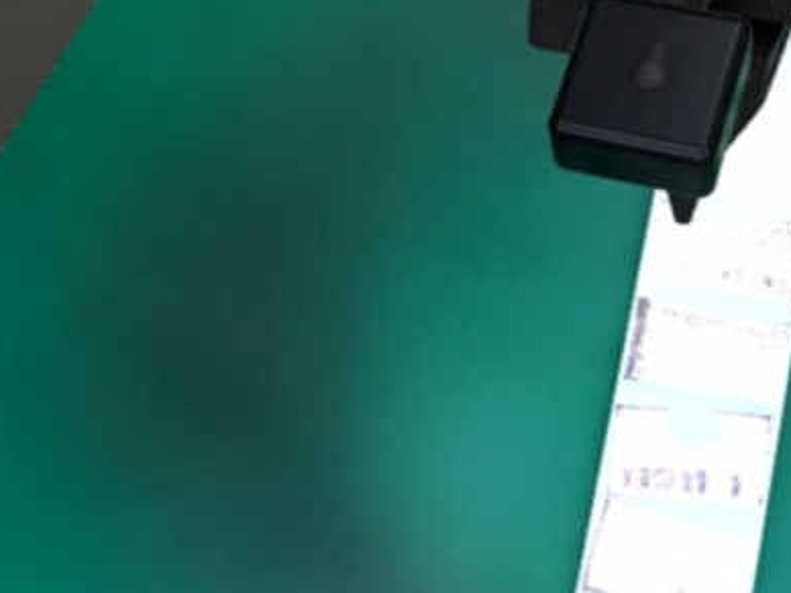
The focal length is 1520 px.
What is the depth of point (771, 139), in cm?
59.7
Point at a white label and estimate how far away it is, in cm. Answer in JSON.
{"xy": [673, 349], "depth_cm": 57.6}
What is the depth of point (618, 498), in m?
0.563
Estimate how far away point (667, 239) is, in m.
0.589
